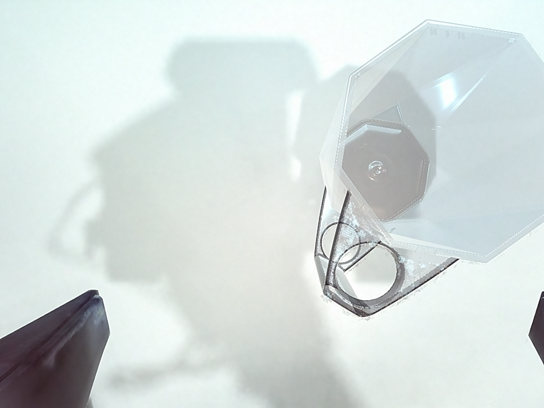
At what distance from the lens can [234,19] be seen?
0.234 m

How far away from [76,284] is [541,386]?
28.0cm

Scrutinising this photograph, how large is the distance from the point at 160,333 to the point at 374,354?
127mm

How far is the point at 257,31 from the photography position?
234mm

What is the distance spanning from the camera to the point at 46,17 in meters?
0.236

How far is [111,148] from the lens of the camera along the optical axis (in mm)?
234

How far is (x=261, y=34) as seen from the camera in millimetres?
234

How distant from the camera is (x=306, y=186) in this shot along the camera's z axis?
0.232m

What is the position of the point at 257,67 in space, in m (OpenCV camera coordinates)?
(-0.009, -0.081, 0.234)

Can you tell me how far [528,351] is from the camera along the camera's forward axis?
23.0 centimetres

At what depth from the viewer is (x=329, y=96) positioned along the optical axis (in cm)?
23.3

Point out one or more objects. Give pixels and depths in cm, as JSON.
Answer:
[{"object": "clear plastic container", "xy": [430, 149], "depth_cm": 22.3}]

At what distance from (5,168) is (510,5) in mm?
316

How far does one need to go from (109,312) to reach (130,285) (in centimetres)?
2.0

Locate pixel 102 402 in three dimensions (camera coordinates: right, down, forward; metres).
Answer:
(-0.100, 0.118, 0.232)
